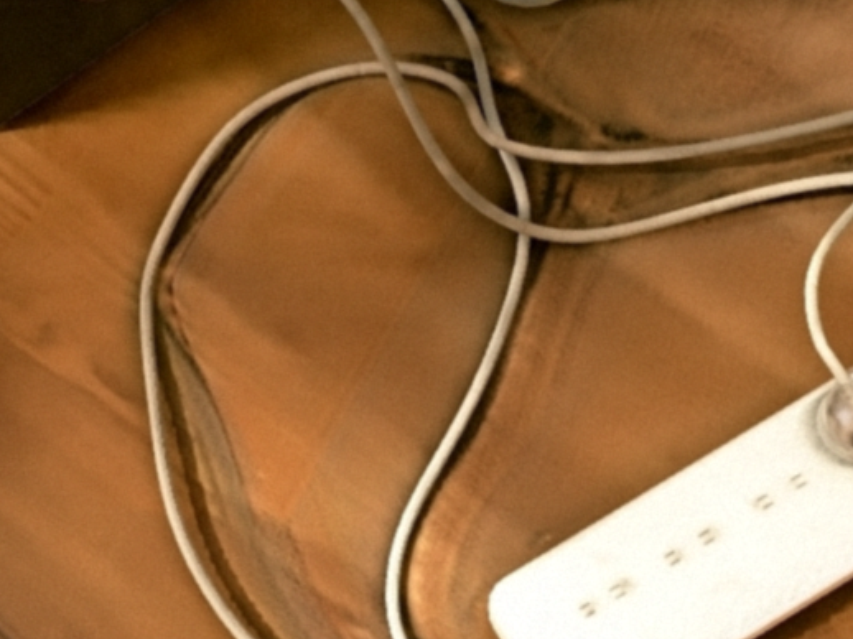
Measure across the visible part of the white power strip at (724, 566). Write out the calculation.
True size ≈ 6.9 cm
Edge pixels: (670, 477), (764, 632)
Size in pixels = √((764 − 670)² + (632 − 477)²) = 181 px
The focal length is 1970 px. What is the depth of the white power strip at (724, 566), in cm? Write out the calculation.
Depth = focal length × true size ÷ size in pixels = 1970 × 6.9 ÷ 181 = 75.1 cm
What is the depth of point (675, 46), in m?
0.913
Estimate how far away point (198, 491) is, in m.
0.863
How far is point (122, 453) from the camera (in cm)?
87.4
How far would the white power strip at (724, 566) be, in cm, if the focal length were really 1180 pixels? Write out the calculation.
Depth = focal length × true size ÷ size in pixels = 1180 × 6.9 ÷ 181 = 45.0 cm
